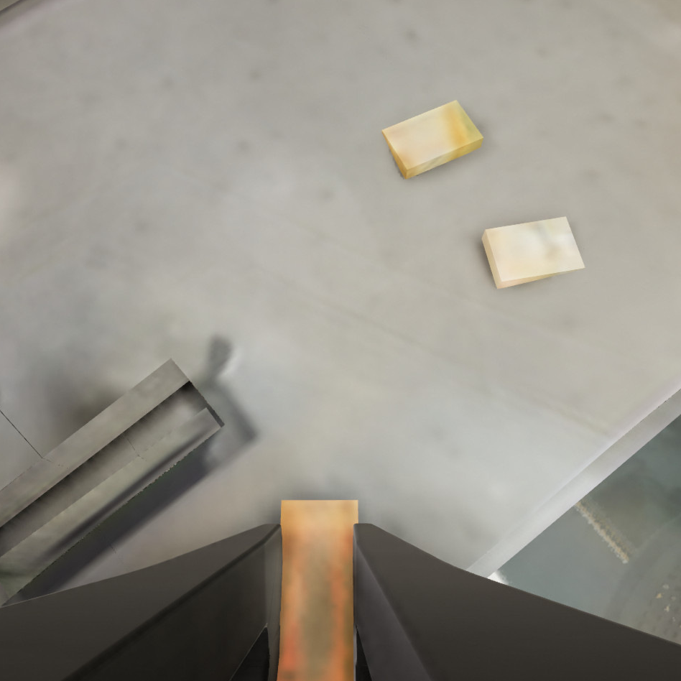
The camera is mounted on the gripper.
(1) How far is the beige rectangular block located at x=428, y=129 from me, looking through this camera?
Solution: 0.122 m or so.
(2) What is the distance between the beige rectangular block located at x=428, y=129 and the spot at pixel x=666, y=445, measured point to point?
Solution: Roughly 0.167 m in a straight line.
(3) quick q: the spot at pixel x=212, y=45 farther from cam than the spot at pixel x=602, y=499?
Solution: No.
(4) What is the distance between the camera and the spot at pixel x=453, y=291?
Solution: Maybe 0.112 m.
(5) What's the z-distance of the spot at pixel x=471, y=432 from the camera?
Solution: It's 0.095 m away.
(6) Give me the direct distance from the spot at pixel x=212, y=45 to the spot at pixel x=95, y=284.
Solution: Somewhere around 0.064 m.
